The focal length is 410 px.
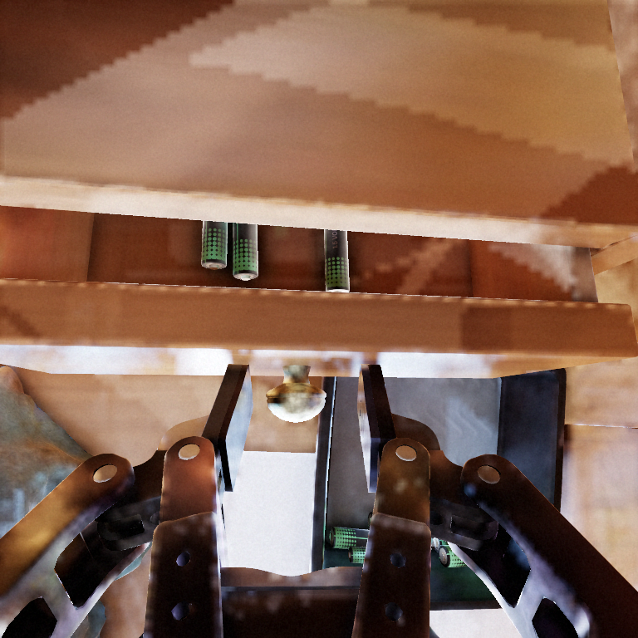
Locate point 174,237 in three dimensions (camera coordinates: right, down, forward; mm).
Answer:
(-64, -37, 184)

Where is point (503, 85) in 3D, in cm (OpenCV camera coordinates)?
(5.5, -7.0, 12.3)

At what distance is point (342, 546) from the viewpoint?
0.303 meters

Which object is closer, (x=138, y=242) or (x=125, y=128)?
(x=125, y=128)

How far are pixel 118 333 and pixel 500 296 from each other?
14.7 cm

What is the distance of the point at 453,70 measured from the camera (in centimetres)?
12.2

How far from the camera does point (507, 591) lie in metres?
0.094

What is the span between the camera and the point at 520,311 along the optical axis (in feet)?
0.400

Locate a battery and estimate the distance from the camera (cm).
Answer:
[246, 263], 17.5 cm

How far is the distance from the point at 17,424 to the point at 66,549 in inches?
9.26

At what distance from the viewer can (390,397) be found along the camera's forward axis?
1.060ft

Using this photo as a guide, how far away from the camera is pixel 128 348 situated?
0.349 ft

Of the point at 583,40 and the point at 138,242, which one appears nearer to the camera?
the point at 583,40

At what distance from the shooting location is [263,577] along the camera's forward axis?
0.077 meters

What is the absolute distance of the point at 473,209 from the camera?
11.3 cm

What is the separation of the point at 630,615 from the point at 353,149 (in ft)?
0.373

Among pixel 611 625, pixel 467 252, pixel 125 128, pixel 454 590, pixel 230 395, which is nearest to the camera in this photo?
pixel 611 625

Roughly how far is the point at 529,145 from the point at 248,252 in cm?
11.0
